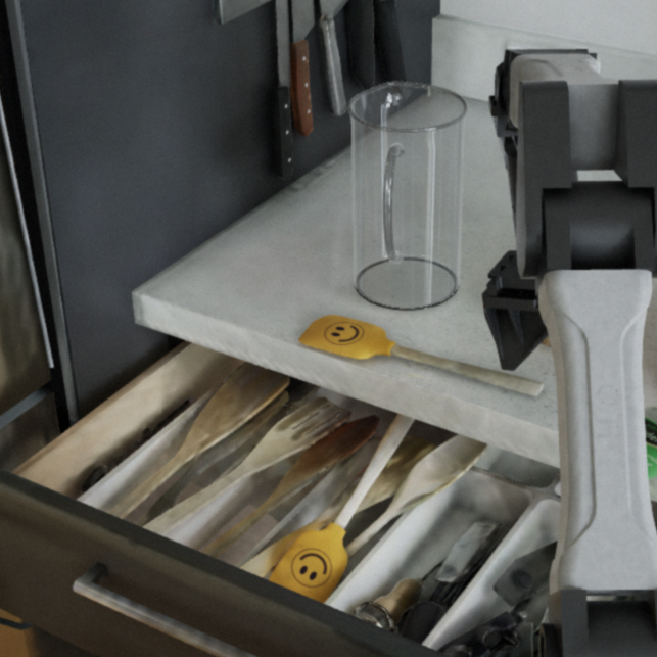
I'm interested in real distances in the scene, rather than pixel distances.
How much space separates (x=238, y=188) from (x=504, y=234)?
0.979ft

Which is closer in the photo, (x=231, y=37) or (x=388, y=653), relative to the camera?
(x=388, y=653)

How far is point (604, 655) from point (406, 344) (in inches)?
22.15

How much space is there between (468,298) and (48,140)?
0.441 m

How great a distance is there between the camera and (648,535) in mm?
792

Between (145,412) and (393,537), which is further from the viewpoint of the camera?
(145,412)

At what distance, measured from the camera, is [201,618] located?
1135mm

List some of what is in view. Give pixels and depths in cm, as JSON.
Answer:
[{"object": "clear container", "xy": [393, 239], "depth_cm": 126.6}, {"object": "wooden turner", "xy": [221, 416], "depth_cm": 140.3}, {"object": "wooden utensil", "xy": [282, 443], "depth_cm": 135.4}]

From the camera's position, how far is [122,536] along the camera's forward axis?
3.769 ft

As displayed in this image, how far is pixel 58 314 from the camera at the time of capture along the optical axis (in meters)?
1.311

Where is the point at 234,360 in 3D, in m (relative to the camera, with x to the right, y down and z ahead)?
(-0.106, 0.036, 1.532)

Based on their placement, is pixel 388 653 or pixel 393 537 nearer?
pixel 388 653

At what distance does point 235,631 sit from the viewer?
111.8cm

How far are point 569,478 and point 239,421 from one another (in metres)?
0.626

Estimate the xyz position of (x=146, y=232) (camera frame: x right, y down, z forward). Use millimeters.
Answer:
(-186, -98, 1394)

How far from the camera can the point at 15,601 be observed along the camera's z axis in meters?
1.289

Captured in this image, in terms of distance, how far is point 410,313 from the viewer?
1351 mm

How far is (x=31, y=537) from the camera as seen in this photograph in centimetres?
122.1
